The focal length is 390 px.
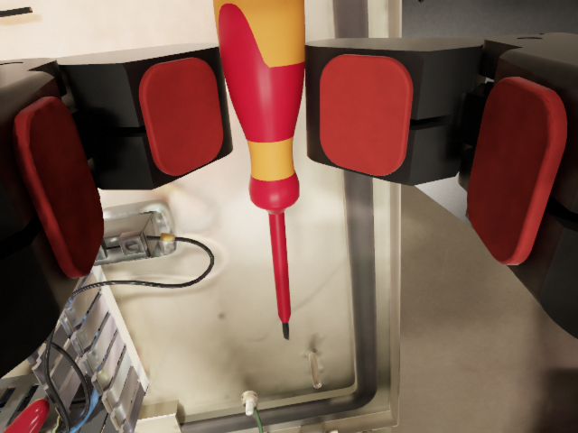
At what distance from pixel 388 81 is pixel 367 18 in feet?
0.305

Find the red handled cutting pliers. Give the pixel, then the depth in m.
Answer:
[33,417], 0.196 m

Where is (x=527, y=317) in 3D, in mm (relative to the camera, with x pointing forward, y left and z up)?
(1476, -915, -389)

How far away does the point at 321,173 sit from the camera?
21.9 centimetres

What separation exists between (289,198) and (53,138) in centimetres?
8.5

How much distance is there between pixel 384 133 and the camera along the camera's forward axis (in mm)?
111

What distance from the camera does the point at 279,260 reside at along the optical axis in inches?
6.43

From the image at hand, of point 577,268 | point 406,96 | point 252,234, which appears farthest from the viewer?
point 252,234

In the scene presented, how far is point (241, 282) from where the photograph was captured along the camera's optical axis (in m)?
0.246

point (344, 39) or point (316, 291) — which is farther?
point (316, 291)

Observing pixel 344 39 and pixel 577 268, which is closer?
pixel 577 268

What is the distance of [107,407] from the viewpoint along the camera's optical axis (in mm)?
216

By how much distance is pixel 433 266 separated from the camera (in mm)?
1391

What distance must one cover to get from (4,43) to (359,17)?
0.534 ft

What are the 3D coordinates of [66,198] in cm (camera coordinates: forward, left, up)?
(7.5, 4.3, 0.3)

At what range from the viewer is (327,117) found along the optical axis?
0.122 meters

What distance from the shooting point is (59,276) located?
0.073m

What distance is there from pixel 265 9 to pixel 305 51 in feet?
0.064
